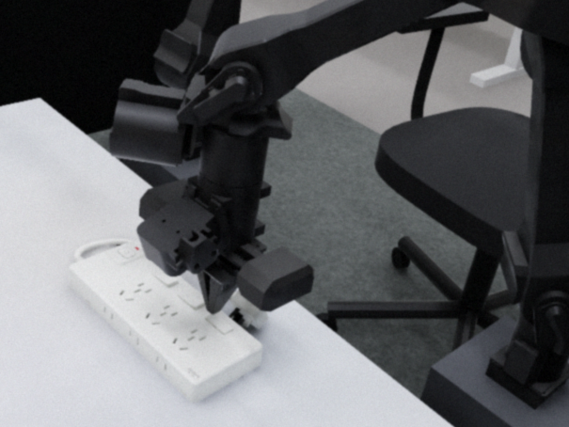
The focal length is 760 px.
Query: Estimate the camera's range to the white power strip at <130, 285>. Report lengths in centimeters.
Result: 78.0 cm
Query: In this picture, how far from the camera is pixel <116, 188>, in centimeters?
Result: 97.5 cm
Query: Please compute the straight-line distance between the white power strip at <130, 285> and pixel <90, 96>. Report lengths in centimeters.
Result: 161.5 cm
Query: Tell me the distance from the viewpoint to pixel <90, 96>. Report lengths in centimeters.
Result: 227.9 cm
Query: Estimate the distance between the camera and pixel <97, 9>. Report lengths in centimeters.
Result: 214.8 cm
